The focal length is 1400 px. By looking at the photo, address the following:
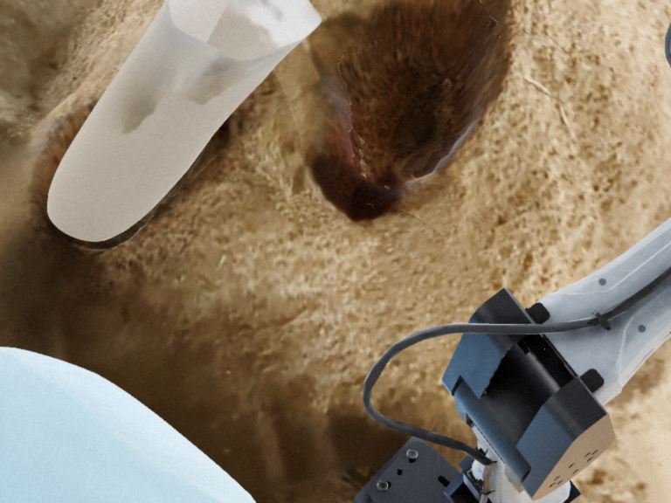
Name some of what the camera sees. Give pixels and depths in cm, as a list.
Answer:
- brown mound [473,171]: 133.2 cm

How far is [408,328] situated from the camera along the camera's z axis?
1344 mm

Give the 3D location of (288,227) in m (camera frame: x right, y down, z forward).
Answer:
(-0.044, -0.023, 1.322)

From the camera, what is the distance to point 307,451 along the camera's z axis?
134.2 centimetres

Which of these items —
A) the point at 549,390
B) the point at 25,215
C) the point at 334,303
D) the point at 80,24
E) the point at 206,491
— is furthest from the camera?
the point at 80,24

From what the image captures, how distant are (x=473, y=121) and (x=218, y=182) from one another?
25.4 centimetres

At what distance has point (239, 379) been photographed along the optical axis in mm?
1350

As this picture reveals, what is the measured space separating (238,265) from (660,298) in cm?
63.7

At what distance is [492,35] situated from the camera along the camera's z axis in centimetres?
136.4

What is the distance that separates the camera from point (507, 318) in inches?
30.53

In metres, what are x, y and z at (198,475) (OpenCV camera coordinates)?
(-0.108, 0.177, 1.109)

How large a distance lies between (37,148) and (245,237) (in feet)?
0.88

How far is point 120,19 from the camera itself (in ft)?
4.93

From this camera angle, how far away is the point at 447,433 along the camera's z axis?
4.444ft

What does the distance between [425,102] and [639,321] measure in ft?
2.32

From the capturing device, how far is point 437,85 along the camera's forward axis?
4.735 ft

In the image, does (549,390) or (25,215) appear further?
(25,215)

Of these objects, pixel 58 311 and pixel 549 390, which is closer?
pixel 549 390
